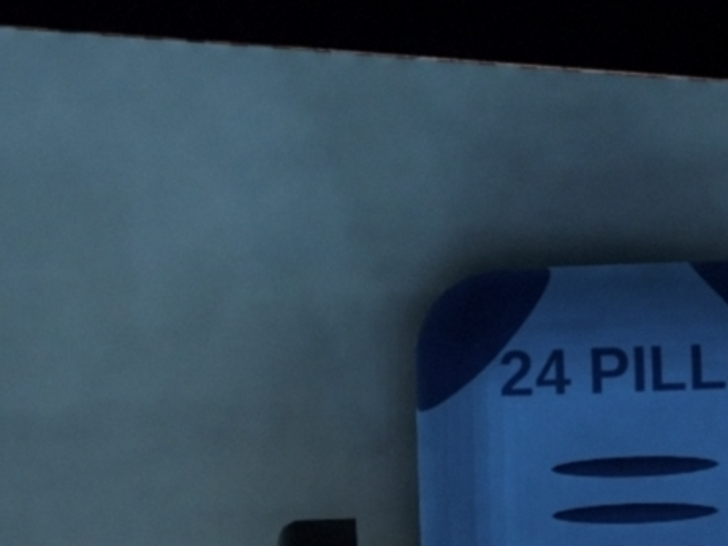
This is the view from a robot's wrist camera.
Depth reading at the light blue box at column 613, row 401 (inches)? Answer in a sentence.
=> From the lens, the light blue box at column 613, row 401 is about 7.3 inches away.
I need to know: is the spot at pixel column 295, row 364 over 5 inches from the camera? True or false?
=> true
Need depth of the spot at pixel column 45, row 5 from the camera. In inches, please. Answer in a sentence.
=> In this image, the depth of the spot at pixel column 45, row 5 is roughly 8.3 inches.
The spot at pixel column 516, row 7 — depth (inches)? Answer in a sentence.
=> The depth at the spot at pixel column 516, row 7 is 8.1 inches.
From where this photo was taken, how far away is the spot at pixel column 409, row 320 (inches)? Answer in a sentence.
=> The camera sees the spot at pixel column 409, row 320 at a depth of 8.1 inches.
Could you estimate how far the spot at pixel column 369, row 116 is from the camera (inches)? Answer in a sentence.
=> The spot at pixel column 369, row 116 lies at roughly 7.9 inches from the camera.
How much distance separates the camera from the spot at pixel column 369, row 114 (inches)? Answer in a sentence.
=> In camera coordinates, the spot at pixel column 369, row 114 has a depth of 7.9 inches.
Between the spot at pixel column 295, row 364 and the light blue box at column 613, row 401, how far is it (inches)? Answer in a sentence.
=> The direct distance between the light blue box at column 613, row 401 and the spot at pixel column 295, row 364 works out to 1.5 inches.
